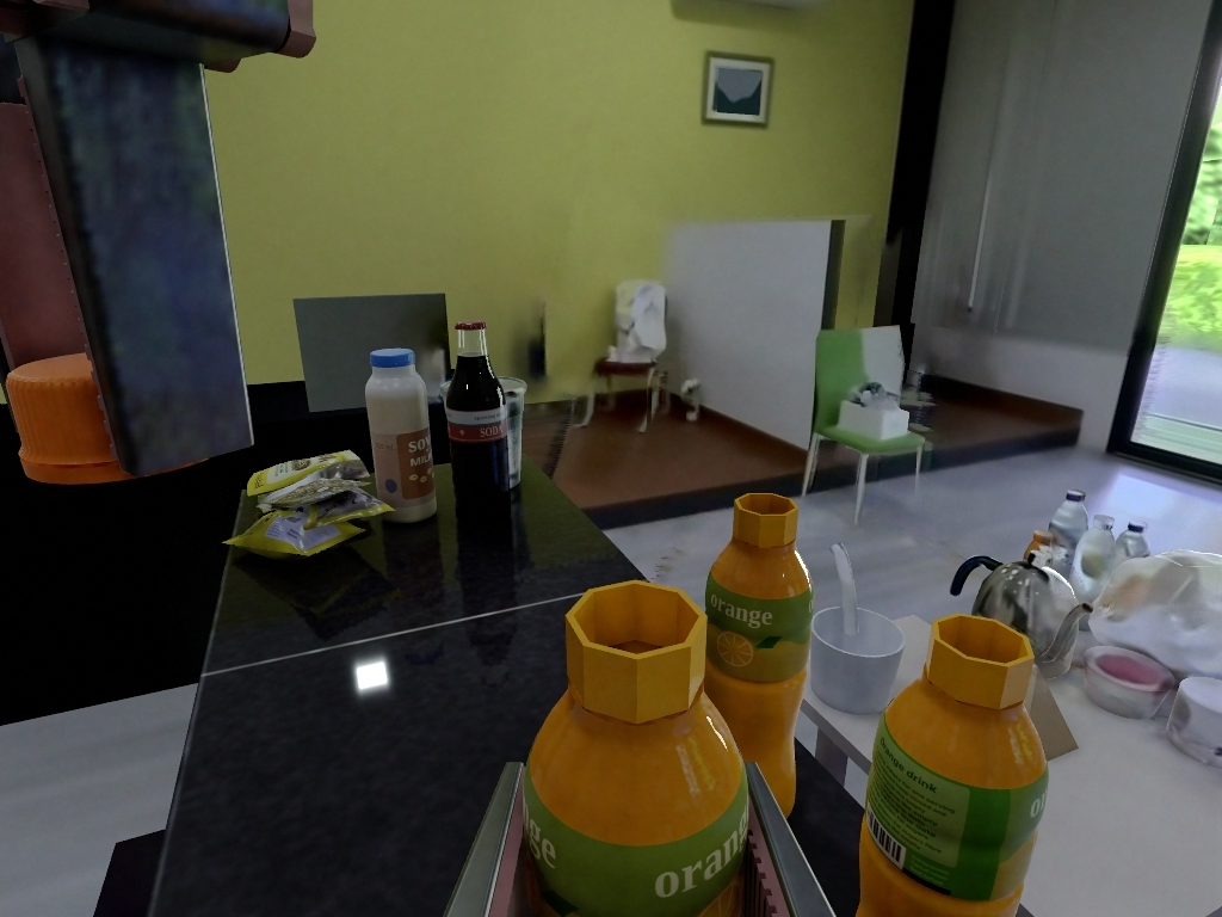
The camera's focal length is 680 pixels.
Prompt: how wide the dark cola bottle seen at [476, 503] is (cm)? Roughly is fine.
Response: It's about 5 cm across.

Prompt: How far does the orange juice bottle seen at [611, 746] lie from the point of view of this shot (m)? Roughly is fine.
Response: Close to 0.12 m.

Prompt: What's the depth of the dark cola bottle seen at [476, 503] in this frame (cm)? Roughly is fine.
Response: Somewhere near 64 cm.

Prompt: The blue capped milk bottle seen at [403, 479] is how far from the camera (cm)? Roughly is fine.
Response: Looks like 64 cm.

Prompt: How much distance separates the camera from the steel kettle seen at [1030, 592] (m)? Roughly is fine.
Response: Around 1.09 m.

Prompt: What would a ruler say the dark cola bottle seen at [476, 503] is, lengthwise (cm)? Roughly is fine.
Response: Best guess, 18 cm.

